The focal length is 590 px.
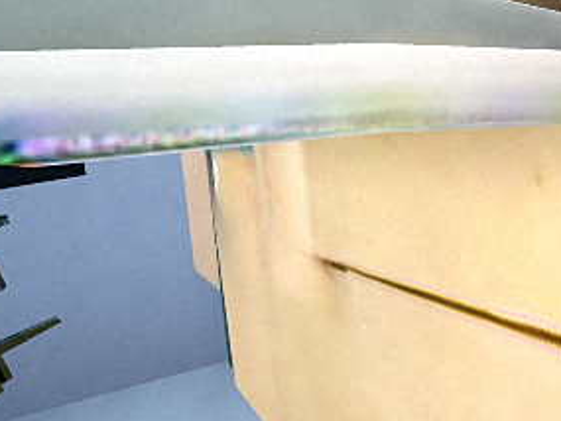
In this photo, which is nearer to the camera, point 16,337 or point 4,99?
point 4,99

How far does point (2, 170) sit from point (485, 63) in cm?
13.2

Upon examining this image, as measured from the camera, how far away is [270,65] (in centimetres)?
15.6

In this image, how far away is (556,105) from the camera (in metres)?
0.19

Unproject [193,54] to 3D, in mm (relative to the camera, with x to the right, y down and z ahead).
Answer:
(-19, -38, 152)

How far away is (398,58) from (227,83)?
0.05 m

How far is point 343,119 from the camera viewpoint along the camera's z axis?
165 mm

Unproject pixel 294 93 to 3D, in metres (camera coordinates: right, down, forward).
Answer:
(0.005, -0.031, 0.158)

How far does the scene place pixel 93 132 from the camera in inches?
5.70

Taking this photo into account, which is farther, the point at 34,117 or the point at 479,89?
the point at 479,89

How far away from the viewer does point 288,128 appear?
0.527 feet

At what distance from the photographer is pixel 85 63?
0.471ft

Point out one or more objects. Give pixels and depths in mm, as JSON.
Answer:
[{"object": "white post", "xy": [4, 124], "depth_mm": 139}]

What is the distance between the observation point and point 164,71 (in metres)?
0.15

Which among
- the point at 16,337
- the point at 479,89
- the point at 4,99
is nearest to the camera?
the point at 4,99

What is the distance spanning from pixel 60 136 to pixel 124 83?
0.02 meters

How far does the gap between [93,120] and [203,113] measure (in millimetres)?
24

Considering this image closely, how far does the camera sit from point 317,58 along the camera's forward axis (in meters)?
0.16
